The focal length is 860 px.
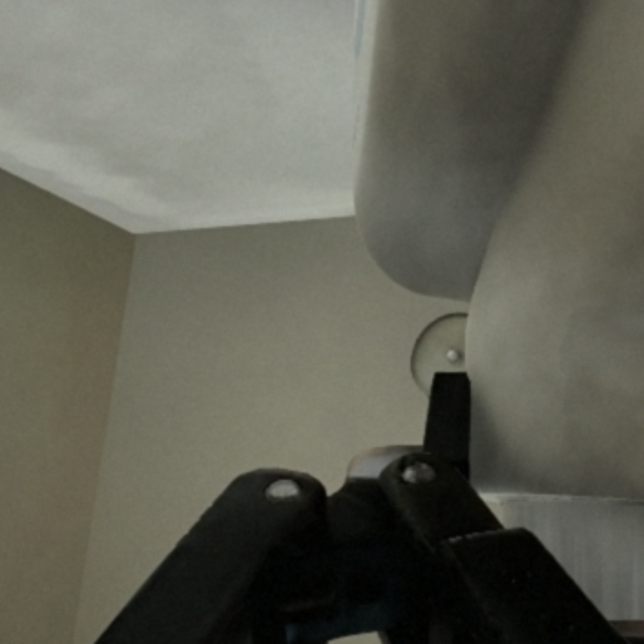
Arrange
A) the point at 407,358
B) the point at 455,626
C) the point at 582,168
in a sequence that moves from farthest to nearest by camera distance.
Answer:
the point at 407,358
the point at 582,168
the point at 455,626

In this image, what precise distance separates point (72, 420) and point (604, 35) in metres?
1.036

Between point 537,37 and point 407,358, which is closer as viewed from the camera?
point 537,37

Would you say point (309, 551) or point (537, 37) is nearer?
point (309, 551)

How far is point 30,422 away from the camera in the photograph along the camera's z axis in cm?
103.6

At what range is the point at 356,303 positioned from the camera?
1.032 metres

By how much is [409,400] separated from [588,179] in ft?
2.808

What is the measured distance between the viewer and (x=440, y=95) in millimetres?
152

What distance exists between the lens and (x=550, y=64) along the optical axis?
146 millimetres

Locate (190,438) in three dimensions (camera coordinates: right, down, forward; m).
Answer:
(-0.157, 0.141, 1.087)

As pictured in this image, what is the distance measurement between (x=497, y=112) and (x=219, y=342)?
965 mm

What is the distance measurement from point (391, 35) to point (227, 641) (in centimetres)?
10.5

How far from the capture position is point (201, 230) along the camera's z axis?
1157mm

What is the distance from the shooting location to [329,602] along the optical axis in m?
0.123

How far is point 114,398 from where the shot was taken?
1.152m

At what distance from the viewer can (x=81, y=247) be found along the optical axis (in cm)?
111.1

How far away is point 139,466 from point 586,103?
3.392ft

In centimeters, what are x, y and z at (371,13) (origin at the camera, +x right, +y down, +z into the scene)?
(1.0, -6.1, 16.7)

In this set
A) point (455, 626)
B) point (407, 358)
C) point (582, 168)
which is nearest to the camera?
point (455, 626)

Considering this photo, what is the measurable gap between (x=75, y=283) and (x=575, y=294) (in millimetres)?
1027

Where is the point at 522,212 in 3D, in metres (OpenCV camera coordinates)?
(0.036, -0.020, 0.151)

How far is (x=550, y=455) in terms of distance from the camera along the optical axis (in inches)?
5.15

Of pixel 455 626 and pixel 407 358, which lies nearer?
pixel 455 626
